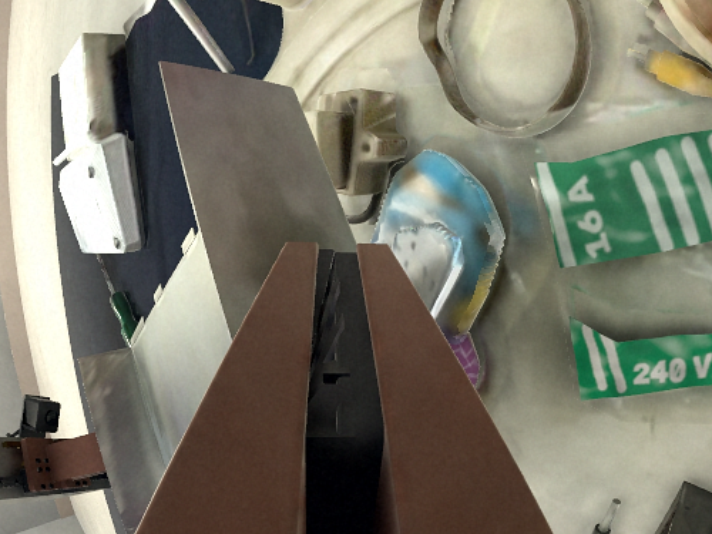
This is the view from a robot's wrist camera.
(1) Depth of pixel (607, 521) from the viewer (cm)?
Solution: 16.1
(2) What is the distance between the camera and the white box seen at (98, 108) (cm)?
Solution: 48.1
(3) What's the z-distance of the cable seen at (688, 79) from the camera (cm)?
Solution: 11.9
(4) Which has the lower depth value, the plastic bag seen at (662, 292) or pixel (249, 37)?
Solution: plastic bag seen at (662, 292)
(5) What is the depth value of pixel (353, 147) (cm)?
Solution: 20.7
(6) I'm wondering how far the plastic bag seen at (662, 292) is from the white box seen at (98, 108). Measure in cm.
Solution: 56.7
